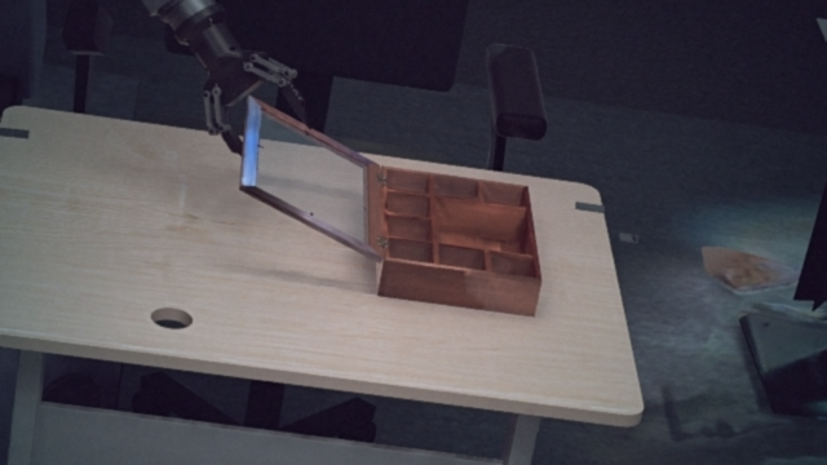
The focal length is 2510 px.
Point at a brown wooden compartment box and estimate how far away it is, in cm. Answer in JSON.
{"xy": [317, 189], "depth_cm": 306.1}
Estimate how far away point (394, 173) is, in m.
3.222
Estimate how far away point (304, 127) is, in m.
3.186
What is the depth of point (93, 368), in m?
3.689
